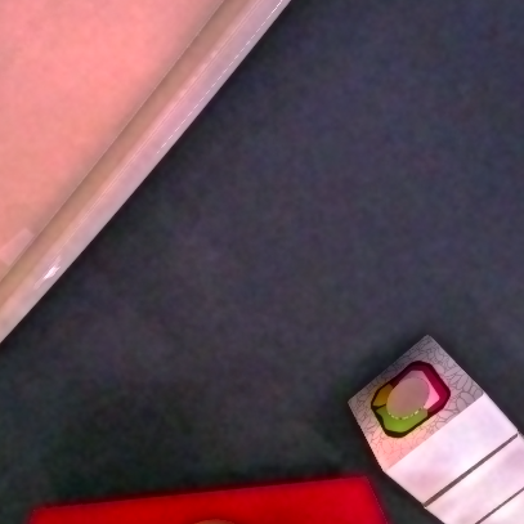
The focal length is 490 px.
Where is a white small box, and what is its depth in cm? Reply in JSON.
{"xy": [421, 412], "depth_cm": 15.0}
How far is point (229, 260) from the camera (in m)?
0.147
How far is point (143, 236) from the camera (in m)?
0.139
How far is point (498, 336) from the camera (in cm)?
17.7
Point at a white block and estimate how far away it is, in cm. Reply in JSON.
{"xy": [461, 511], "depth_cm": 15.9}
